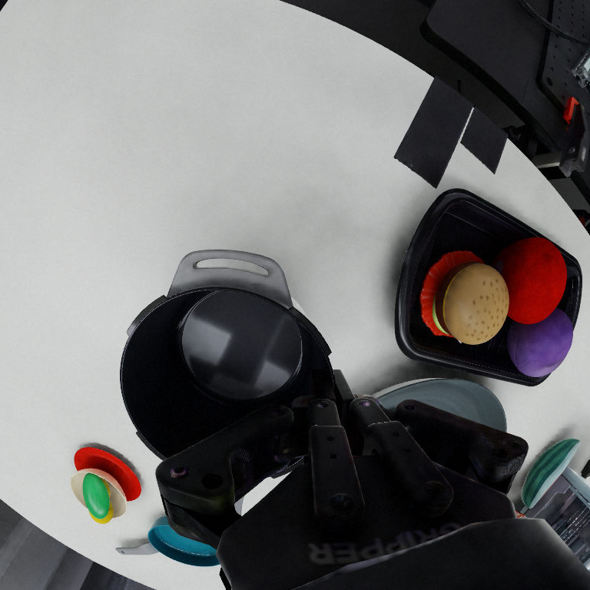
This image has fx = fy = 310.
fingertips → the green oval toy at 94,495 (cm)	32
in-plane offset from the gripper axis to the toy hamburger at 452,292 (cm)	11 to the right, 4 up
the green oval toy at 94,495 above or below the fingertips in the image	below
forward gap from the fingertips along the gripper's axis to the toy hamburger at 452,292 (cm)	5
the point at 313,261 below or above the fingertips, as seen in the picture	above
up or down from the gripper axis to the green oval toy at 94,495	down
